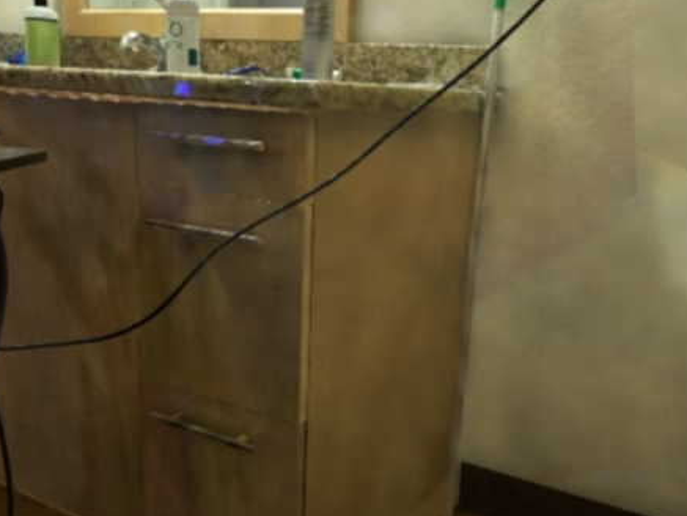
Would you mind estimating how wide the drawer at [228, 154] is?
Something like 0.12m.
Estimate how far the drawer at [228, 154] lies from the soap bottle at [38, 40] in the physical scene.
It's about 0.89m.
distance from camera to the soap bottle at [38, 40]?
Around 1.65m.
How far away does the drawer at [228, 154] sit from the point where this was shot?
It's 1.03m away.
